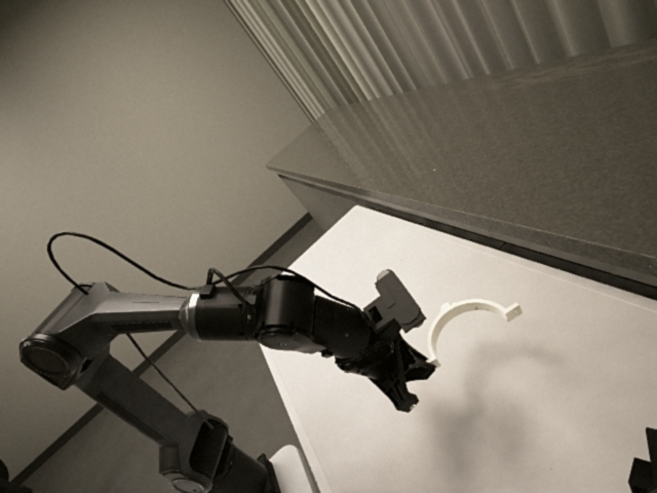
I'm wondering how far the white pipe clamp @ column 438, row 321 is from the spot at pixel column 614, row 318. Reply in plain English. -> Just about 221 mm.
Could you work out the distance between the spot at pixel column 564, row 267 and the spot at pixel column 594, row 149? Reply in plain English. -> approx 195 mm
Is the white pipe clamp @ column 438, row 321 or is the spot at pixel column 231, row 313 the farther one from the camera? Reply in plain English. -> The white pipe clamp @ column 438, row 321 is farther.
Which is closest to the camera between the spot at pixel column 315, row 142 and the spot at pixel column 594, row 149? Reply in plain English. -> Going with the spot at pixel column 594, row 149.
